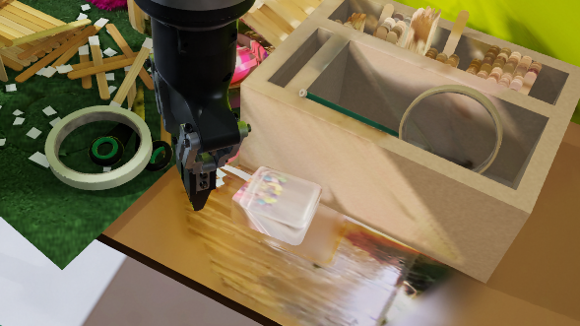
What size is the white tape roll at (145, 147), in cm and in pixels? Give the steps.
Physical span ≈ 9.8 cm
Edges: (45, 147), (152, 147)
Span in the image = 152 − 45 = 107 px
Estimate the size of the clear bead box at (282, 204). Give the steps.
Physical span ≈ 6.9 cm
Edges: (240, 188), (313, 217)
Span in the image = √((313 − 240)² + (217 − 188)²) = 79 px
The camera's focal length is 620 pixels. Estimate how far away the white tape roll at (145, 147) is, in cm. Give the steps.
Depth = focal length × physical span ÷ span in the image = 620 × 9.8 ÷ 107 = 56.8 cm
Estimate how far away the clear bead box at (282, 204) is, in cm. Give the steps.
Depth = focal length × physical span ÷ span in the image = 620 × 6.9 ÷ 79 = 54.2 cm
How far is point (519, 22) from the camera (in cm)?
61.4
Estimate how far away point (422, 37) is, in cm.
57.9
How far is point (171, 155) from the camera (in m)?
0.589
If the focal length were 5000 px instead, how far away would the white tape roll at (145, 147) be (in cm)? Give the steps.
Depth = focal length × physical span ÷ span in the image = 5000 × 9.8 ÷ 107 = 457.9 cm
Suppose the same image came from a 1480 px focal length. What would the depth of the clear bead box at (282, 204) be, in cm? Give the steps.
Depth = focal length × physical span ÷ span in the image = 1480 × 6.9 ÷ 79 = 129.3 cm
